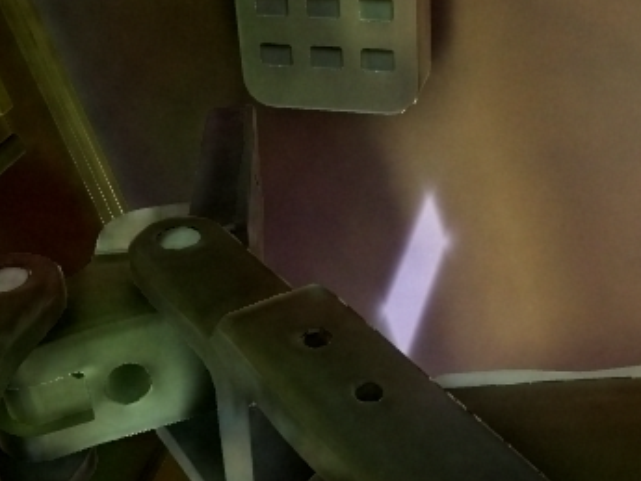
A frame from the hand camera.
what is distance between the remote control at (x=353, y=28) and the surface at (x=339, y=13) 0.2in
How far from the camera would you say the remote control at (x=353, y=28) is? 9.8in
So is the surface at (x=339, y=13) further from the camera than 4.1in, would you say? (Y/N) Y
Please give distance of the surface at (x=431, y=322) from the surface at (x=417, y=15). 4.2in
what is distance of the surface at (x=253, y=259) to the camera 4.4in
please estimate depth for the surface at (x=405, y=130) 11.1in
